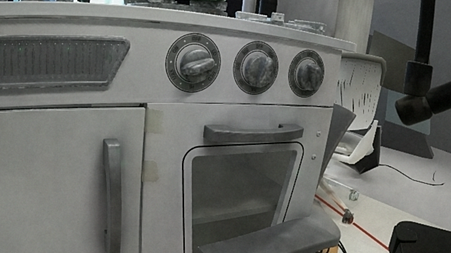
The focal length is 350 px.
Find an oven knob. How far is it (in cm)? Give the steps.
Position in the image: (253, 74)
Edge pixels: (244, 70), (273, 71)
Size in the image = √((273 − 244)² + (71 − 70)²) = 29 px
Physical size ≈ 3.0 cm
Distance from the camera = focal length × physical size / size in the image = 350 × 3.0 / 29 = 36.2 cm
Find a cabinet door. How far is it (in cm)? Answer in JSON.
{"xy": [35, 181], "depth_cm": 29.1}
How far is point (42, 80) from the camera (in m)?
0.266
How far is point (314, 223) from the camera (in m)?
0.453
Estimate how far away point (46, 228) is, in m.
0.311
